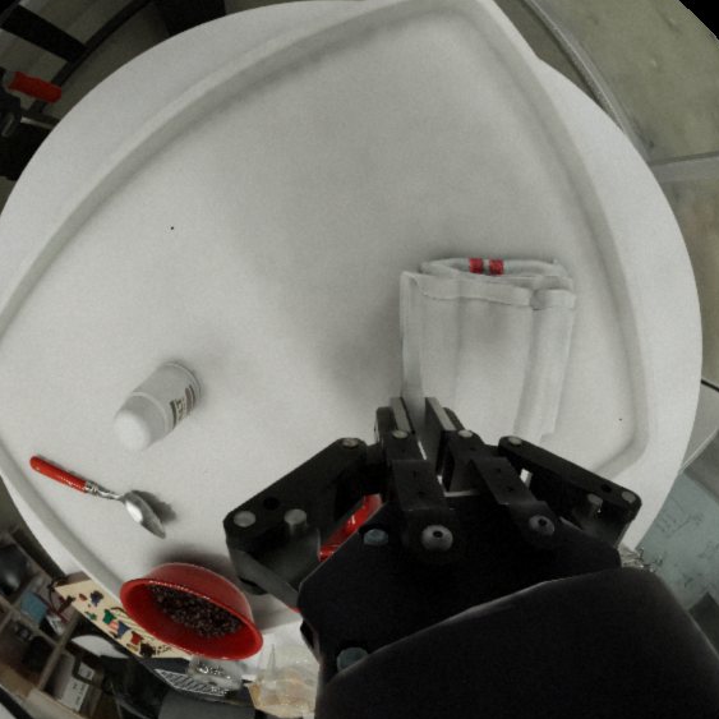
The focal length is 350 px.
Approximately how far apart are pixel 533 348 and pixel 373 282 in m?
0.12

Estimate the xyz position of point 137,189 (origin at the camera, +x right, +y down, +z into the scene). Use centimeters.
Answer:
(-15.7, -12.5, 19.2)

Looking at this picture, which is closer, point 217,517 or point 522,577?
point 522,577

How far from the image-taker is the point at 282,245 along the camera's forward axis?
0.695 ft

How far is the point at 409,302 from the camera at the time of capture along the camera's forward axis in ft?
0.54

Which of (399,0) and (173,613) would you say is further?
(173,613)

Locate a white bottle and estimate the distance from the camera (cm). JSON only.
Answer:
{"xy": [164, 411], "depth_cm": 18.7}

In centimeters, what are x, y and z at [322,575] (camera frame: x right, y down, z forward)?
(-0.8, 4.6, 6.3)

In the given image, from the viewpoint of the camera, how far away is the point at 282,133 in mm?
190

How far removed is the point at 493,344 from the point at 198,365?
0.686 ft

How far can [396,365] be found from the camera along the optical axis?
238 mm

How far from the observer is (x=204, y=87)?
0.507ft

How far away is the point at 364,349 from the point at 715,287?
1846 millimetres

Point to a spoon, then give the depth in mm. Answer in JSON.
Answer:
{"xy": [141, 511], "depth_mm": 268}

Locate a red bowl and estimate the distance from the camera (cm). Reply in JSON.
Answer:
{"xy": [206, 580], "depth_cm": 26.3}

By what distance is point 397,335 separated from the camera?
0.23m

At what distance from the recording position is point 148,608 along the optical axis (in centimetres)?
27.3

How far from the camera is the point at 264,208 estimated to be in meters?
0.20

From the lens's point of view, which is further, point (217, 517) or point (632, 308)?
point (217, 517)

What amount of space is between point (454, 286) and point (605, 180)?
0.574 ft
